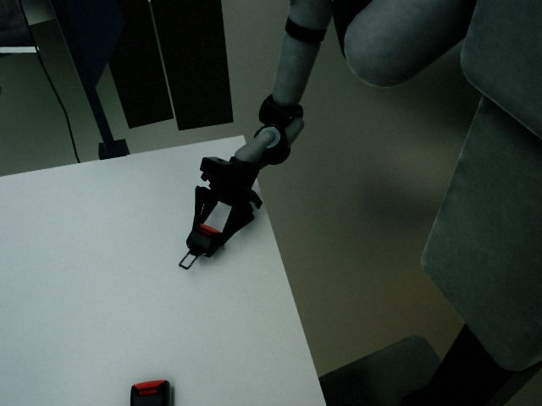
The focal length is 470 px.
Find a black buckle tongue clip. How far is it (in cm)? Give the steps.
Pixel: (209, 238)
Edges: (186, 242), (212, 255)
Size in pixels = √((212 - 186)² + (255 - 242)²) = 29 px
Real size ≈ 4.8 cm
Distance from the camera = focal length · real size / size in pixels = 470 · 4.8 / 29 = 77.8 cm
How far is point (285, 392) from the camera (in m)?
0.648
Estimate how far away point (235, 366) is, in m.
0.673
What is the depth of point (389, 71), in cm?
42.7
